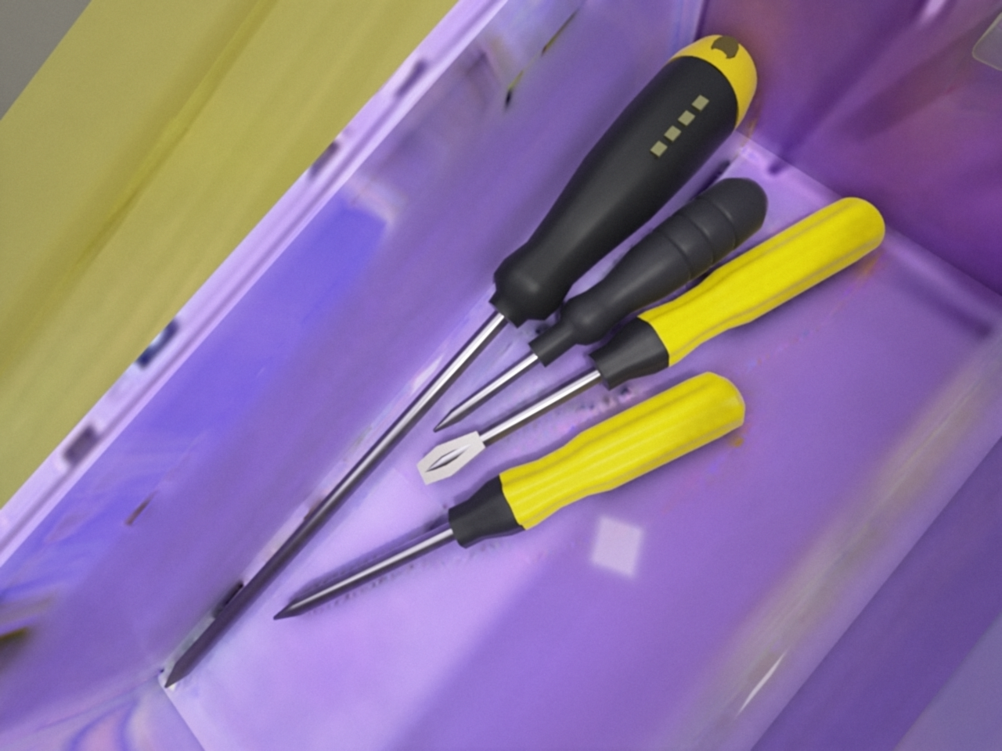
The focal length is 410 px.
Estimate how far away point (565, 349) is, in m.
0.114
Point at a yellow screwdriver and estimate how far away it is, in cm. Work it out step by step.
Position in the image: (564, 468)
Edge pixels: (275, 620), (738, 391)
Size in the image = √((738 − 275)² + (620 − 391)²) = 517 px
True size ≈ 13.7 cm
Distance from the camera = focal length × true size ÷ size in the image = 410 × 13.7 ÷ 517 = 10.9 cm
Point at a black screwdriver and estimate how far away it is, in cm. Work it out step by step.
Position in the image: (693, 237)
Edge pixels: (432, 430), (762, 188)
Size in the image = √((762 − 432)² + (430 − 188)²) = 409 px
True size ≈ 10.8 cm
Distance from the camera = focal length × true size ÷ size in the image = 410 × 10.8 ÷ 409 = 10.8 cm
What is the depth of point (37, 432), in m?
0.148
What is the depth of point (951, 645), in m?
0.083
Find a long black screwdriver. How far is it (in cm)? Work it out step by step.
Position in the image: (596, 219)
Edge pixels: (165, 684), (744, 49)
Size in the image = √((744 − 165)² + (684 − 49)²) = 859 px
True size ≈ 23.3 cm
Distance from the camera = focal length × true size ÷ size in the image = 410 × 23.3 ÷ 859 = 11.1 cm
